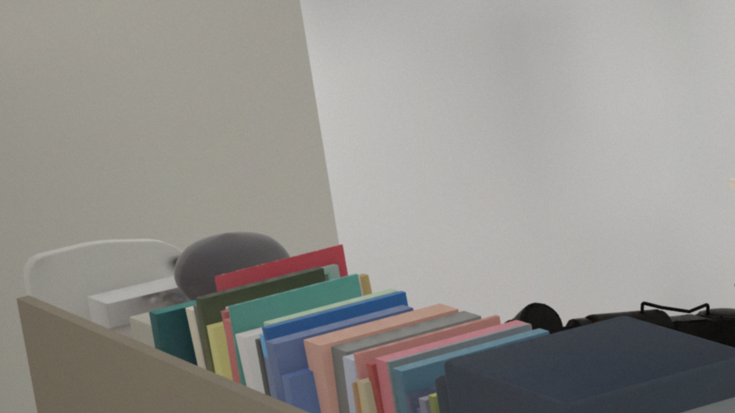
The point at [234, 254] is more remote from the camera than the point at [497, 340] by 2.6 ft.
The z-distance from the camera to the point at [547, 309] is 13.0 ft.
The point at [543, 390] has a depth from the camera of 8.5 ft.
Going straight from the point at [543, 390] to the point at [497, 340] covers 1.3 ft.
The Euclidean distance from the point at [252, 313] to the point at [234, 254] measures 1.4 ft.
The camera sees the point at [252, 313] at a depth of 11.1 ft.
